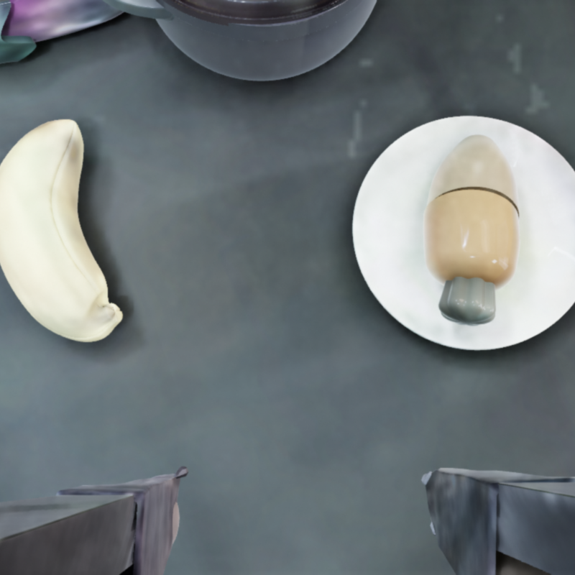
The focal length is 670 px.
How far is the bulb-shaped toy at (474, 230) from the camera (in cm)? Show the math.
Actual span ≈ 3.5 cm
Opposite edges: (423, 230), (519, 230)
Span in pixels = 519 - 423 = 96 px
Distance from the camera = focal length × actual span / span in pixels = 670 × 3.5 / 96 = 24.4 cm
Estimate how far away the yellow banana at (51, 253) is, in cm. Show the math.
Actual span ≈ 8.4 cm
Opposite edges: (25, 135), (71, 339)
Span in pixels = √((71 - 25)² + (339 - 135)²) = 209 px
Distance from the camera = focal length × actual span / span in pixels = 670 × 8.4 / 209 = 26.9 cm
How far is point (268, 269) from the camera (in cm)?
28.7
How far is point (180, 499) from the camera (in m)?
0.27
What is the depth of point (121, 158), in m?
0.30
